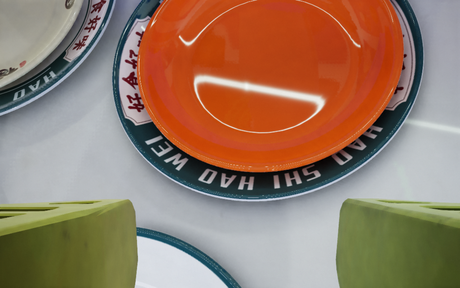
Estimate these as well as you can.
> How far forward until the jaws are level with the point at (31,23)?
28.5cm more.
> What's the approach distance from the fingertips to the point at (240,150)?
Something like 18.9cm.
> how much to nudge the hand left or right for the point at (240,150)
My estimate is 0.5cm to the right.
